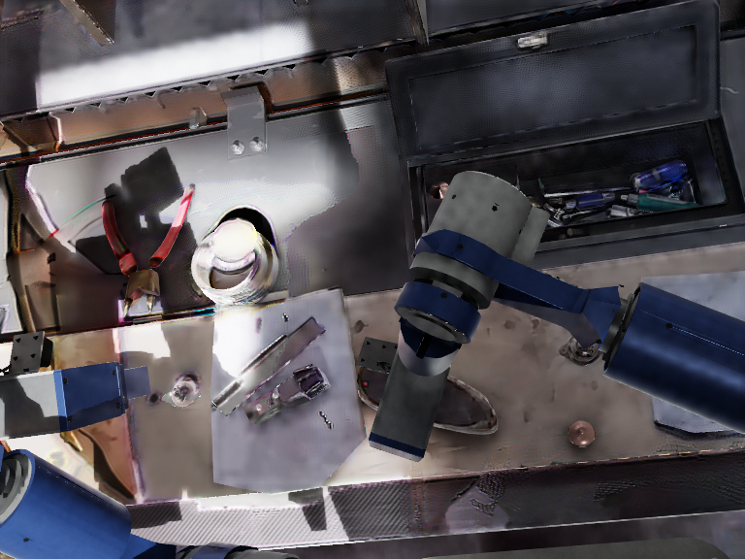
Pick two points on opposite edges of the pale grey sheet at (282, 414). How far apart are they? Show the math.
Actual span ≈ 21.2 cm
Endpoints: (265, 301), (295, 490)
Apparent span = √((295 - 265)² + (490 - 301)²) = 191 px
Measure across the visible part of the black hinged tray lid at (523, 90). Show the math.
Actual span ≈ 36.3 cm
Endpoints: (392, 113), (719, 56)
Apparent span = √((719 - 392)² + (113 - 56)²) = 332 px
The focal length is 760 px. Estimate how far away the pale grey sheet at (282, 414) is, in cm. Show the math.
Distance = focal length · actual span / apparent span = 760 · 21.2 / 191 = 84.4 cm
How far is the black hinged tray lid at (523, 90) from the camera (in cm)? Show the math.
Distance = focal length · actual span / apparent span = 760 · 36.3 / 332 = 83.1 cm
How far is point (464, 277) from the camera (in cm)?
44.2
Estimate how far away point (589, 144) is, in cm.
89.4
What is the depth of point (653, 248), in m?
0.816
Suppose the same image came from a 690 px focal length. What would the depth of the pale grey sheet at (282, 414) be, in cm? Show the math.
Distance = focal length · actual span / apparent span = 690 · 21.2 / 191 = 76.6 cm
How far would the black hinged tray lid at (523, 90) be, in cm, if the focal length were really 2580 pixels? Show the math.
Distance = focal length · actual span / apparent span = 2580 · 36.3 / 332 = 282.1 cm
